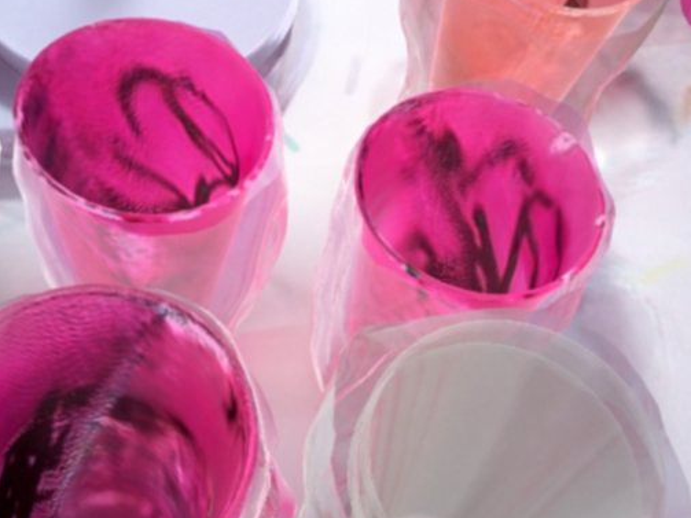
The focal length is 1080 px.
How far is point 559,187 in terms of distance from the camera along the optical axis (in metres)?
0.338

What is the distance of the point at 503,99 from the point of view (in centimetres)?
33.2

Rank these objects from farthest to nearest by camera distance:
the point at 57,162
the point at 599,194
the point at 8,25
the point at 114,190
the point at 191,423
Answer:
the point at 8,25, the point at 114,190, the point at 57,162, the point at 599,194, the point at 191,423

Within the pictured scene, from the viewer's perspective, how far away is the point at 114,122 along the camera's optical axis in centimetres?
35.4

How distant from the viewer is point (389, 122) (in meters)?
0.323

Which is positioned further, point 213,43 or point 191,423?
point 213,43

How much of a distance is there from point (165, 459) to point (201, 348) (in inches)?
2.74

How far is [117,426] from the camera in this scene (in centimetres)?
31.2

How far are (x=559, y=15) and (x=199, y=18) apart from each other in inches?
6.00

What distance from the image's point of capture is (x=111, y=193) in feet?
1.247

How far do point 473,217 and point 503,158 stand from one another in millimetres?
31

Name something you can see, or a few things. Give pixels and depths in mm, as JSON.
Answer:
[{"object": "pink cup", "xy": [171, 150], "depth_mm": 369}]

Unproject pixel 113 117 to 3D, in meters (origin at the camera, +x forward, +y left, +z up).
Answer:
(0.352, 0.076, 0.046)

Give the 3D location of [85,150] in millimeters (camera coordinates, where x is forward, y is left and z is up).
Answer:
(355, 86, 36)

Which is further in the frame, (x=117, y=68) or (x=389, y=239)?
(x=389, y=239)

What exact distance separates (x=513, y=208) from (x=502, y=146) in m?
0.025

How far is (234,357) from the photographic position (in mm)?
253

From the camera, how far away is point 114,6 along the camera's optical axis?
0.430m
